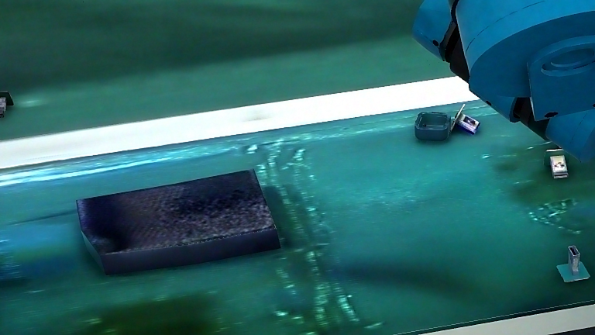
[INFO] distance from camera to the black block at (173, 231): 1.45 m.
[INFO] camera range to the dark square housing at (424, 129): 1.58 m.
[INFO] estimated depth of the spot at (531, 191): 1.51 m.
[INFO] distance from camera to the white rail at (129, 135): 1.62 m.
